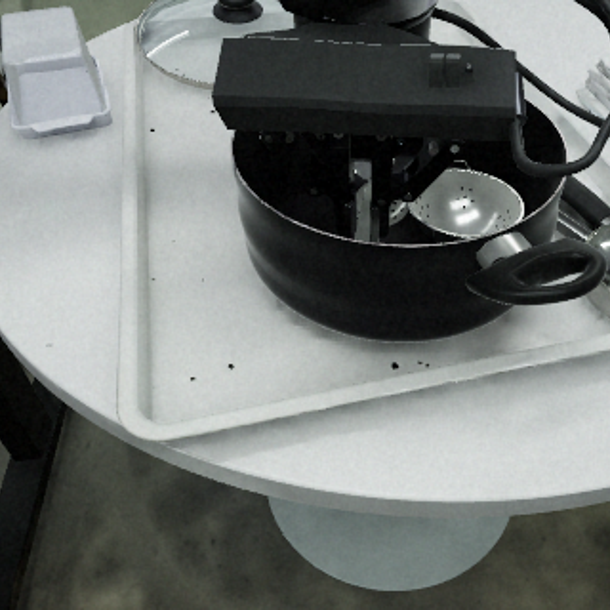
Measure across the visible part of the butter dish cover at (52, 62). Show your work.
Actual size: about 8.4 cm
Edges: (6, 74), (89, 54)
Size in pixels = sqrt((89 - 6)^2 + (74 - 54)^2) = 85 px
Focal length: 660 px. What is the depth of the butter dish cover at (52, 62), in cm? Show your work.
Distance from the camera = focal length * actual size / size in pixels = 660 * 8.4 / 85 = 65.2 cm
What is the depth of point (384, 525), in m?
1.122
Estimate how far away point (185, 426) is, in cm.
39.3
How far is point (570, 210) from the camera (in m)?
0.596
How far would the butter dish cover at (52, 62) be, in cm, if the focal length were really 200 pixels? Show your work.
Distance from the camera = focal length * actual size / size in pixels = 200 * 8.4 / 85 = 19.8 cm
